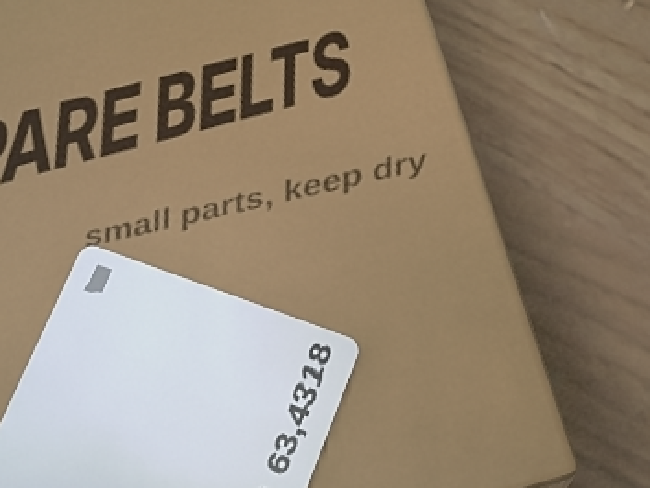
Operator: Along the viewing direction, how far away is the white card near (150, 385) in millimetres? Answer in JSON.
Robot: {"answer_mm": 216}
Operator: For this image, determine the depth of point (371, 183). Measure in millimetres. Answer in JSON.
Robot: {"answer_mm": 224}
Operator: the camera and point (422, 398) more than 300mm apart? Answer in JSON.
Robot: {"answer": false}
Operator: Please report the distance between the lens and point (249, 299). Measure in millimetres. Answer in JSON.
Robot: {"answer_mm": 220}
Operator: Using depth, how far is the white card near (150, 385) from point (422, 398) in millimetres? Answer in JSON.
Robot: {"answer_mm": 47}
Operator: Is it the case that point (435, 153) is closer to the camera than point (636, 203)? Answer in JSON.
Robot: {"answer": true}
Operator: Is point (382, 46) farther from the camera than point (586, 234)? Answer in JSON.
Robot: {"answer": false}
